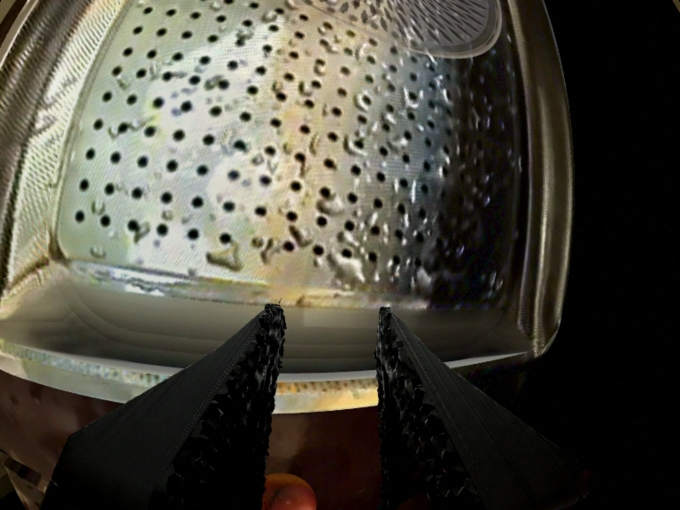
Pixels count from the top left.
Operator: Calculate the distance from the point at [381, 404] to the point at [210, 324]. Answer in meters.
Robot: 0.093 metres
Operator: Could you check which is nearer to the camera, the point at [489, 220] or the point at [237, 448]?
Robot: the point at [237, 448]
Operator: Give me the range from the camera to the point at [381, 404]. Answer in meters.
Robot: 0.082 metres
Operator: How far into the scene is the point at [402, 482], counting from the camera in meters?
Robot: 0.064 metres
Operator: Which one is more distant from the lens: the point at [421, 177] or the point at [210, 324]?
Robot: the point at [421, 177]
